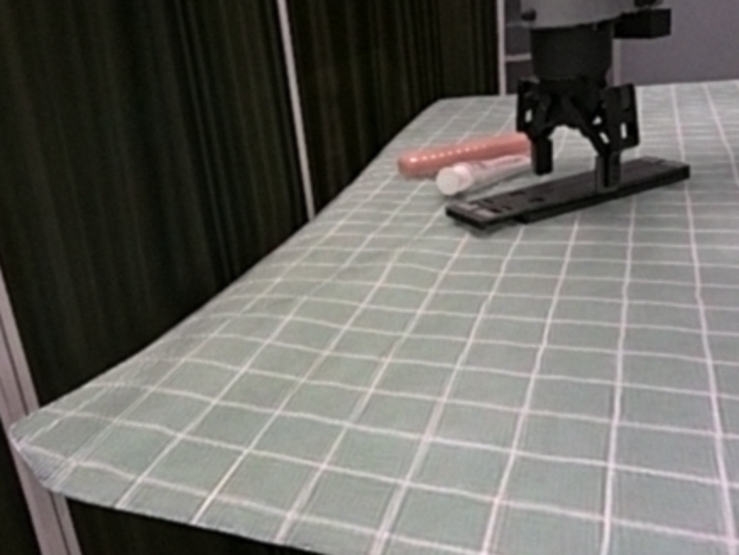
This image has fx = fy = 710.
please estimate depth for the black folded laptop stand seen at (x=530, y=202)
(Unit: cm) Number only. 73.2
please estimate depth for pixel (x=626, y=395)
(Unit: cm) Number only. 44.0
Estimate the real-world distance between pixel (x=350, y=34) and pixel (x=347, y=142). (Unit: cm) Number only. 21.4
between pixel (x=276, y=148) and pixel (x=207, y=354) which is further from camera pixel (x=276, y=148)
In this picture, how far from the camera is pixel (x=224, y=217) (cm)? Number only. 73.0
